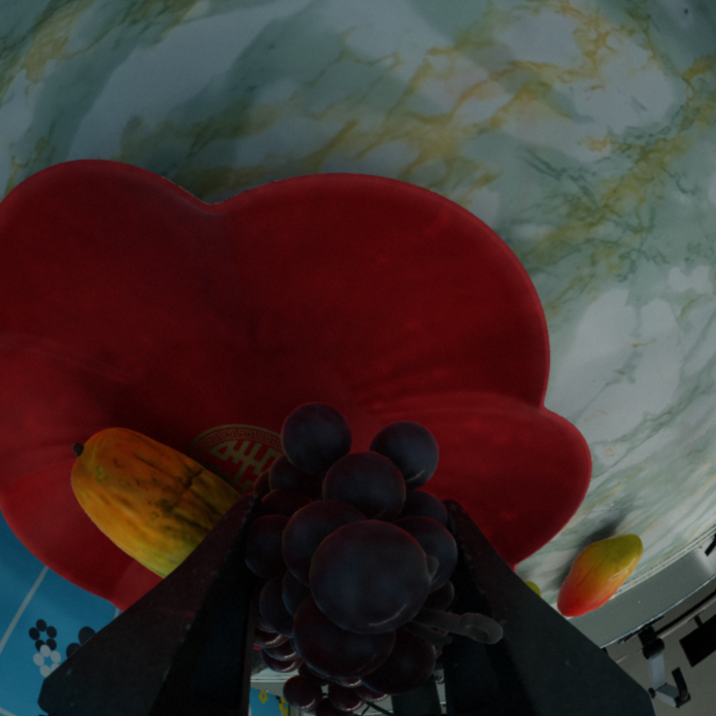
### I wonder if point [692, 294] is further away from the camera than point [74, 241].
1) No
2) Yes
2

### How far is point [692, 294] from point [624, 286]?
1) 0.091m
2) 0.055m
2

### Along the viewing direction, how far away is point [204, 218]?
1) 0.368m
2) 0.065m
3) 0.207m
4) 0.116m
2

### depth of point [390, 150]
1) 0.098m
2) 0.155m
1

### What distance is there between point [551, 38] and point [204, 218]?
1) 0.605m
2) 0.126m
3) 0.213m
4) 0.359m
2

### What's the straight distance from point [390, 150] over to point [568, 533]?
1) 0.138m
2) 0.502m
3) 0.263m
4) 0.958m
3

